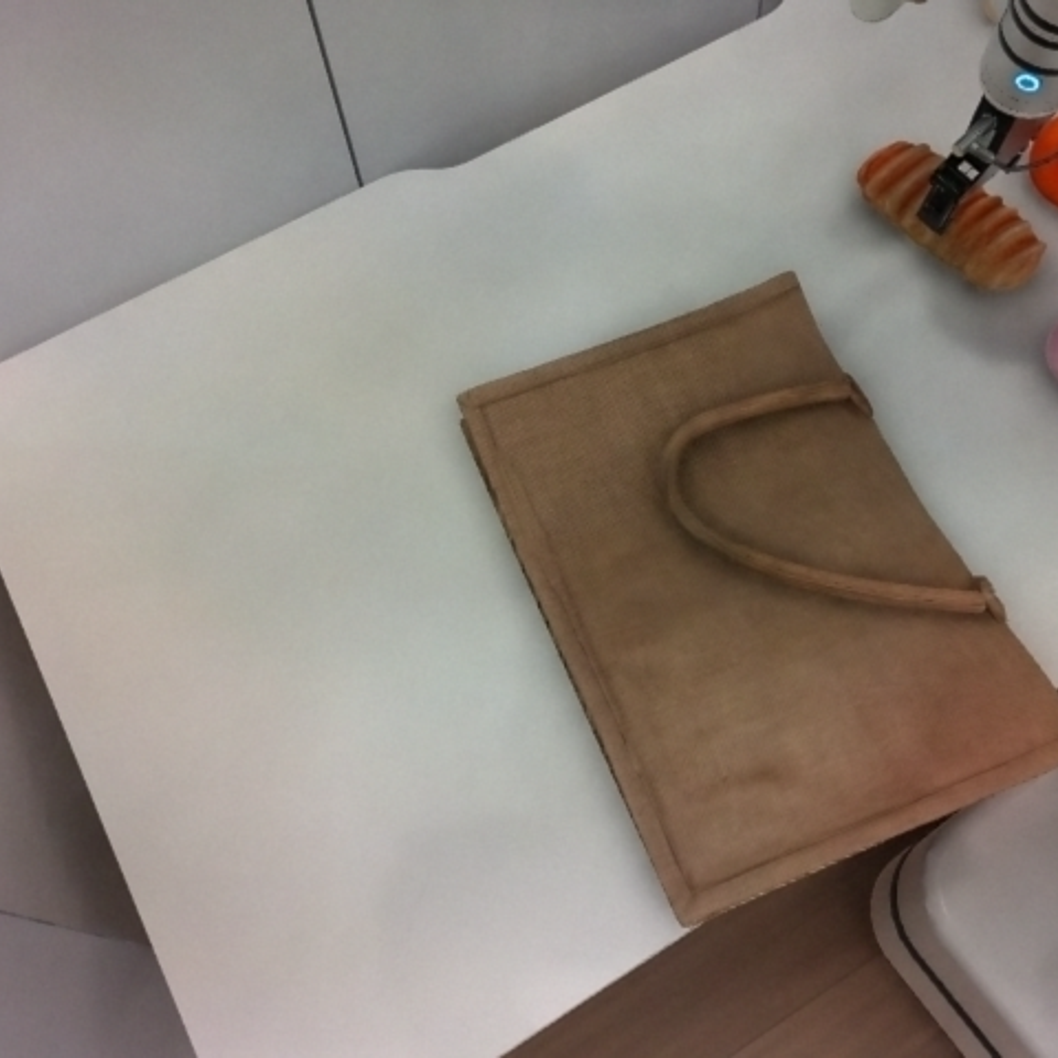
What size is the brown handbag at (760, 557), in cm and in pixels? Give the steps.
Physical size ≈ 36.6 cm
Opposite edges: (658, 324), (885, 839)
Size in the image = √((885 - 658)² + (839 - 324)²) = 563 px
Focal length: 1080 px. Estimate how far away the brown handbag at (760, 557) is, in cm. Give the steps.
Depth = focal length · physical size / size in the image = 1080 · 36.6 / 563 = 70.2 cm
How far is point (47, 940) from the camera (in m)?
0.645
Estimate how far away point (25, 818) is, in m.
0.689
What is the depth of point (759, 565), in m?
0.680
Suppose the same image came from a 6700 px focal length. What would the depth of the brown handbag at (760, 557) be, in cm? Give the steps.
Depth = focal length · physical size / size in the image = 6700 · 36.6 / 563 = 435.6 cm
